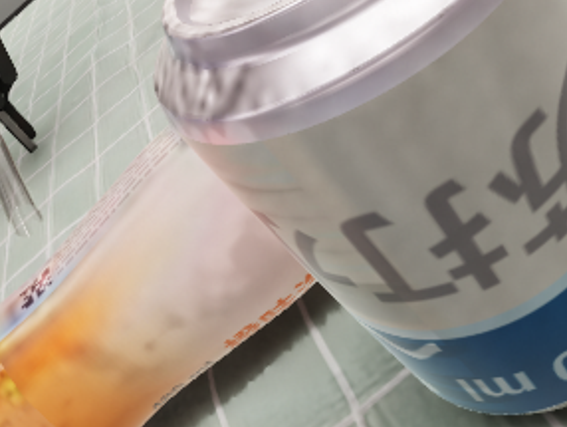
Is the plastic bottle seen at 80,336 in front of the clear tube seen at 2,165, as seen from the camera?
Yes.
Give the depth of point 480,283 relative to the camera. Use millimeters.
92 millimeters.
Where along the depth axis is point 542,134, counting from the camera, in millimeters?
78 millimeters.
Work out how far point 369,42 is from the camera's viewpoint. Use millimeters.
68 millimeters.
how far is it the clear tube seen at 2,165 to the plastic bottle seen at 80,336
Use millimeters.
275 millimeters.
